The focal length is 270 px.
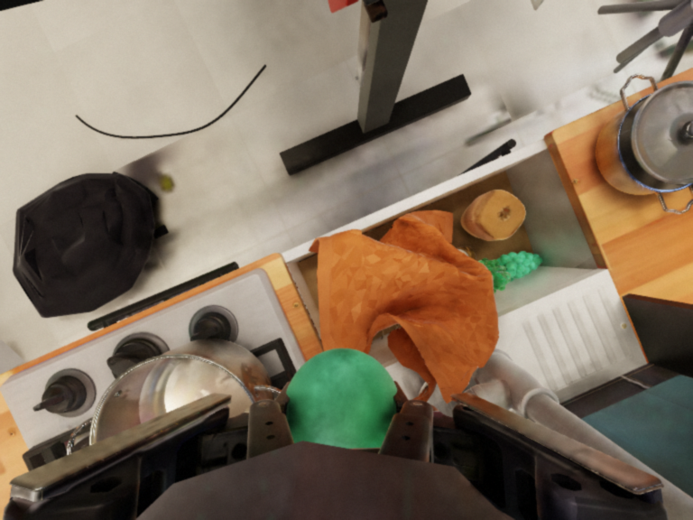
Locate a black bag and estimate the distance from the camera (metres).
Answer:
(78, 266), 0.740 metres

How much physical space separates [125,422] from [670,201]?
1.922ft

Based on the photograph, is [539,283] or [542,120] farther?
[542,120]

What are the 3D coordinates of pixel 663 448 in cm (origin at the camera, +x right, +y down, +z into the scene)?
(22.1, 13.1, 19.1)

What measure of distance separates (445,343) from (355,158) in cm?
73.8

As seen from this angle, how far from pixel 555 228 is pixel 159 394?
0.485m

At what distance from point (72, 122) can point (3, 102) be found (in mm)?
216

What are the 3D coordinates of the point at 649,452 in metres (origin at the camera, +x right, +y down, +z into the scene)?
(0.212, 0.135, 0.192)

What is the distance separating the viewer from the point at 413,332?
0.828ft

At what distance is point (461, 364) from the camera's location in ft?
0.837

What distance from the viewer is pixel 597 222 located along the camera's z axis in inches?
11.89

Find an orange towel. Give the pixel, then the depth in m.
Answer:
(438, 345), 0.246 m

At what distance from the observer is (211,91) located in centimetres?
85.2

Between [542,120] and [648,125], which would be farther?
[542,120]

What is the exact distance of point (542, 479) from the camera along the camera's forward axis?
0.204ft

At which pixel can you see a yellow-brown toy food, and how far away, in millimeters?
(489, 218), 333 millimeters

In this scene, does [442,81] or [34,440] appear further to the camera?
[442,81]

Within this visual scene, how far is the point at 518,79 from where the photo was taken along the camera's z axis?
0.872 m

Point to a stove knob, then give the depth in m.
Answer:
(60, 391), 0.265 m

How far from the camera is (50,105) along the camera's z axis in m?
0.843

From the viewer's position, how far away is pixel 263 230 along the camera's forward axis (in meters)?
0.864
